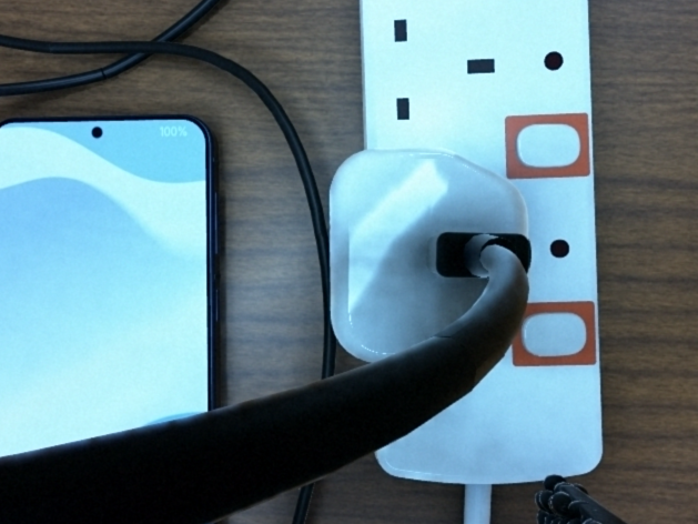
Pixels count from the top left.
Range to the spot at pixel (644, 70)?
roughly 16.2 cm

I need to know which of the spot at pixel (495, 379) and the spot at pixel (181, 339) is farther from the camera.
the spot at pixel (181, 339)

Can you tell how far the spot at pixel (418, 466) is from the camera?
roughly 14.2 cm

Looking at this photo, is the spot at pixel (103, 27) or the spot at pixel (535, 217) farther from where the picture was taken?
the spot at pixel (103, 27)

